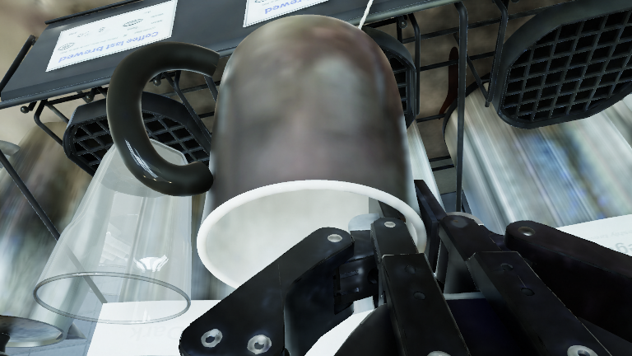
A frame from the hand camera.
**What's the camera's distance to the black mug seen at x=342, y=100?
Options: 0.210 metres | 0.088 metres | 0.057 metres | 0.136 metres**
0.136 metres

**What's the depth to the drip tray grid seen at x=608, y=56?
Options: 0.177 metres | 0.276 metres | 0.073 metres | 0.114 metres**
0.276 metres

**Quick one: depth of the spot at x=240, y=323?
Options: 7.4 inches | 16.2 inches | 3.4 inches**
3.4 inches

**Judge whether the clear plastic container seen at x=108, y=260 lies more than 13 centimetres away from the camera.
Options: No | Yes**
Yes

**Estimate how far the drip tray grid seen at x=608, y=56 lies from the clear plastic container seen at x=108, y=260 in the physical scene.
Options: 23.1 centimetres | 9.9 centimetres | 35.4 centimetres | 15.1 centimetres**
35.4 centimetres

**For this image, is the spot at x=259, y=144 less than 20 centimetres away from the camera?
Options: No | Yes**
Yes

